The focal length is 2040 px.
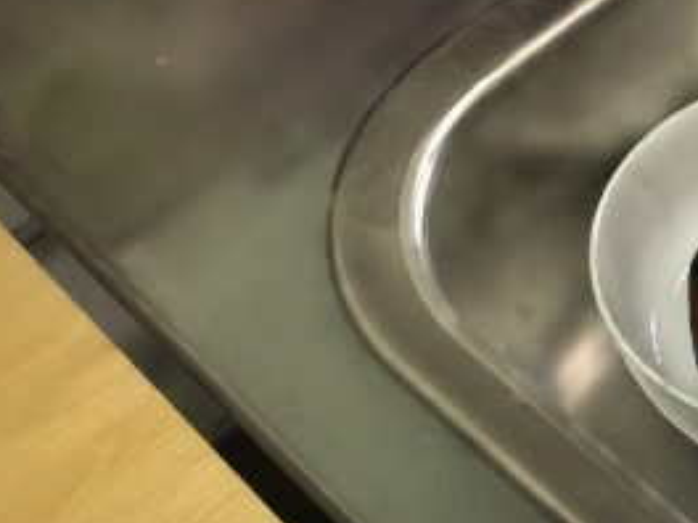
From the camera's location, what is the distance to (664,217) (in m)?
0.834

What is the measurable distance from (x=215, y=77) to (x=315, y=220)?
8.9 centimetres

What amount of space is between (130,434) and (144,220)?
0.099 metres

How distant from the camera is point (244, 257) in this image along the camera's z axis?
2.367 feet

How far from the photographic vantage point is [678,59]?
0.802m

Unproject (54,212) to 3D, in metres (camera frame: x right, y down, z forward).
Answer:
(-0.107, -0.018, 0.758)

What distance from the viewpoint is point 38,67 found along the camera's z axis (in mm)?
810

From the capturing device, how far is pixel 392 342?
0.678 m

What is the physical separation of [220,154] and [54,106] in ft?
0.253

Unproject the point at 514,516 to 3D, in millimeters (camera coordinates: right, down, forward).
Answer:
(51, 79, 627)

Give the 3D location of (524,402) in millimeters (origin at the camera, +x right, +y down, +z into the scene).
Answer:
(56, 45, 649)

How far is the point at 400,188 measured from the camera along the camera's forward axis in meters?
0.721

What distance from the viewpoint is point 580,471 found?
0.628m

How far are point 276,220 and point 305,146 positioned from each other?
1.39 inches

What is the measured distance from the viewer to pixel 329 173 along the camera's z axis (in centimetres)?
73.8

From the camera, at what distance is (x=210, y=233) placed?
2.403ft
